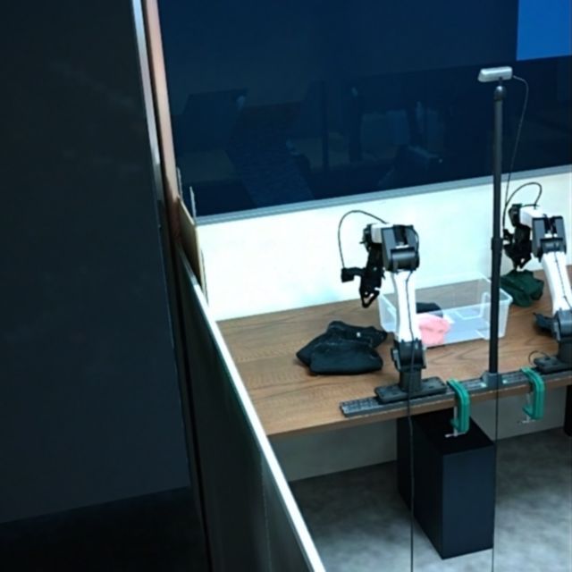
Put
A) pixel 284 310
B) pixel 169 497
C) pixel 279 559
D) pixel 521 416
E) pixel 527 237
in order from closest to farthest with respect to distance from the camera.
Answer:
pixel 279 559, pixel 527 237, pixel 284 310, pixel 169 497, pixel 521 416

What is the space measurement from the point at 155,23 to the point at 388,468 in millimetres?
2004

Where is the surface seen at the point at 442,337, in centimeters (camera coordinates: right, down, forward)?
(50.3, 16.5, 274.0)

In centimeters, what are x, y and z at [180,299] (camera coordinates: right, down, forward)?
(-30.9, 4.1, 251.3)

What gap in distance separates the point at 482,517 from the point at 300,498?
2.385 ft

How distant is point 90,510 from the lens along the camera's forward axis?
10.793ft

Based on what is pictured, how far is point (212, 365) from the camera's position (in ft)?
6.47

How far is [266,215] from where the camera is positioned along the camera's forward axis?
296.7 cm

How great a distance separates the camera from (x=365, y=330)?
110.57 inches

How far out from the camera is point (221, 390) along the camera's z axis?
187.2cm

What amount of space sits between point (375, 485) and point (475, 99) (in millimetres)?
1506

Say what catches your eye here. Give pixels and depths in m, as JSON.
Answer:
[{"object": "black garment", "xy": [322, 357], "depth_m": 2.638}]

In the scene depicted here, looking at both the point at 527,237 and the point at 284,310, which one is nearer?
the point at 527,237

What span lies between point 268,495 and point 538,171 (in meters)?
2.16

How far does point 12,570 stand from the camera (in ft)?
9.83

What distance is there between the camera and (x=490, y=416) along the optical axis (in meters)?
3.52

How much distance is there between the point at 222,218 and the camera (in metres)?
2.93

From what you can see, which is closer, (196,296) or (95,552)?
(196,296)
